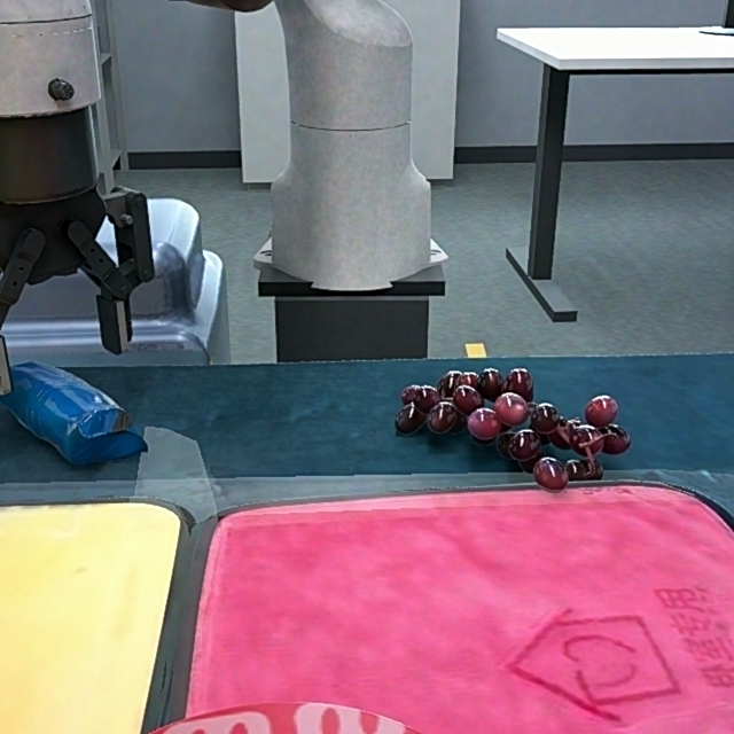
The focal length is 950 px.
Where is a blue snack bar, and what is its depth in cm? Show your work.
Pixel: (47, 397)
Endpoints: (52, 443), (95, 387)
Size in pixels = sqrt((95 - 52)^2 + (443 - 387)^2) = 71 px
Actual size: about 4.4 cm
Depth = focal length * actual size / size in pixels = 950 * 4.4 / 71 = 58.9 cm
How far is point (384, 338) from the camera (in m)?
0.880
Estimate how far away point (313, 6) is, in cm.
78.0
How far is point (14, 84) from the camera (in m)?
0.493
